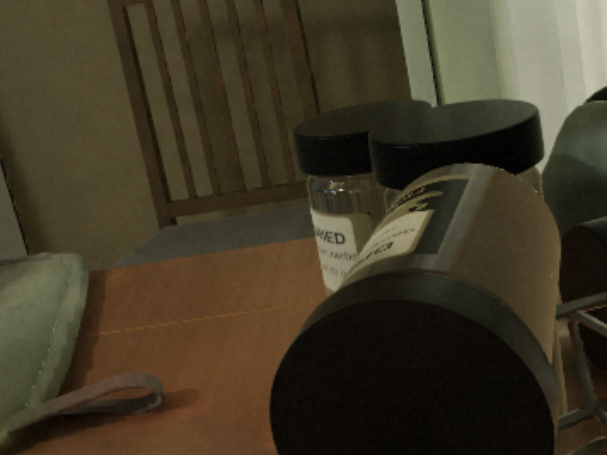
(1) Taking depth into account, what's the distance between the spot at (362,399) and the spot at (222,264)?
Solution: 0.302 m
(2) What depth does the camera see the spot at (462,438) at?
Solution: 0.141 m
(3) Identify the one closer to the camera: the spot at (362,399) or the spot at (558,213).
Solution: the spot at (362,399)
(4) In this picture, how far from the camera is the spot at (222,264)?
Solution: 0.441 m
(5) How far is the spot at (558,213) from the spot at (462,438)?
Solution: 0.196 m
